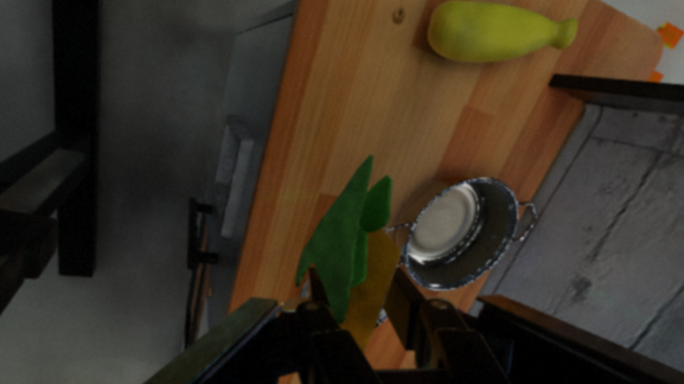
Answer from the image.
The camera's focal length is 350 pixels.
Q1. With the gripper opened to 200 mm, will the silver pot near (481, 222) fit between the fingers? Yes or no?
A1. Yes

Q2. What's the distance to the silver pot near (481, 222) from the camera position in millimetres? Leave out the unit.
A2. 305

Q3. Who's farther from the camera here, the yellow banana near (509, 40) or the yellow carrot toy near (353, 294)?
A3. yellow banana

